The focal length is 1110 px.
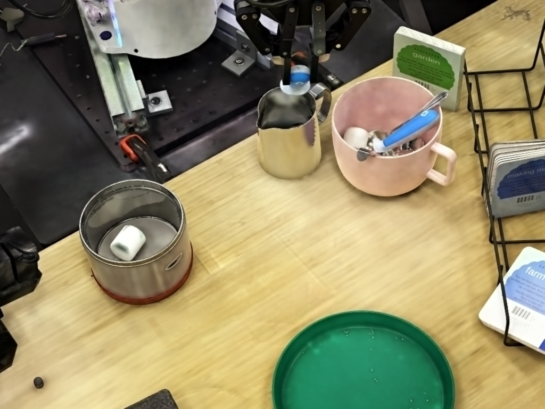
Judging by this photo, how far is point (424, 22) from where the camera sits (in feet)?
8.193

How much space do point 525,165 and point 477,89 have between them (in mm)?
218

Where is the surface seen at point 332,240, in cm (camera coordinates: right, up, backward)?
(6.9, -4.2, -127.4)

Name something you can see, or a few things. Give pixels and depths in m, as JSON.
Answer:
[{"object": "silver metal pot", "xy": [129, 204], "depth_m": 1.261}, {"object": "metal jug", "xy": [299, 146], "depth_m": 1.294}, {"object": "black wire rack", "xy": [484, 169], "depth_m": 1.258}, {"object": "blue handled utensil", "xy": [407, 132], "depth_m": 1.274}, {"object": "marshmallow", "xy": [129, 244], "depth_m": 1.223}]

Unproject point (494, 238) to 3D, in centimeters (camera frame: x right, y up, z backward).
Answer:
(23.9, -3.6, -119.8)

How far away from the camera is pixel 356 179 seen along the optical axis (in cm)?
128.0

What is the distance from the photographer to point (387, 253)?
4.130ft

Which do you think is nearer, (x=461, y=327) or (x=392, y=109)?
(x=461, y=327)

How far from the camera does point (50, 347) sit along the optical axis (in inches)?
47.57

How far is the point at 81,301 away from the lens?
124.3cm

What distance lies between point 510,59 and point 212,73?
393 mm

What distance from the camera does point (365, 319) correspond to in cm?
119.3

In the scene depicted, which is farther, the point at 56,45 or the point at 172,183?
the point at 56,45

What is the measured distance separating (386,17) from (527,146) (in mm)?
430

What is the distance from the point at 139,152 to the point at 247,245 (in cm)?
21.5

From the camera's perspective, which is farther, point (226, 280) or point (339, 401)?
point (226, 280)

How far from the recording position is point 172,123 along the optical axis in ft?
4.740

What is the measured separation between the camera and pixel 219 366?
1183 millimetres
